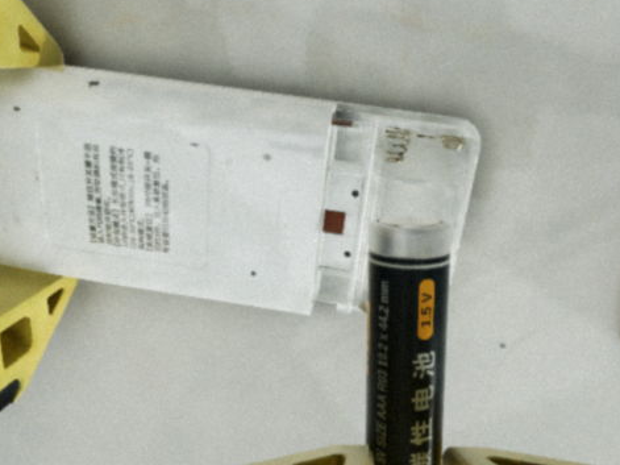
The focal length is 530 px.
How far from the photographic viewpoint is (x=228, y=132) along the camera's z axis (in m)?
0.120

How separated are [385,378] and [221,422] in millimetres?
128

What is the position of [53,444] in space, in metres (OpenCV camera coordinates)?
(-0.092, 0.077, 0.196)

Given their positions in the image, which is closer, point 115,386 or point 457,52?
point 457,52

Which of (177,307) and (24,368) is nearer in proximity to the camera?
(24,368)

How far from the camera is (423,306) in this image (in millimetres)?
61

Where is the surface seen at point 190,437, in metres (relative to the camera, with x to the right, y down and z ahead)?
(-0.041, 0.070, 0.183)

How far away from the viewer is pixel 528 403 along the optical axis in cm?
15.3

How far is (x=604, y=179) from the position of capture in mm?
127

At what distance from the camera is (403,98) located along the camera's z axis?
0.129 meters

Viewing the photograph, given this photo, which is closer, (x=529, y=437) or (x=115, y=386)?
(x=529, y=437)

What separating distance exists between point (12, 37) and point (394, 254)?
0.104 metres

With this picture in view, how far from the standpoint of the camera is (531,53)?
120 millimetres

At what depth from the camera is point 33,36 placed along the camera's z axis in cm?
12.3

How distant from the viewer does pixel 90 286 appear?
0.167m

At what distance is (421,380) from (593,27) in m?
0.097
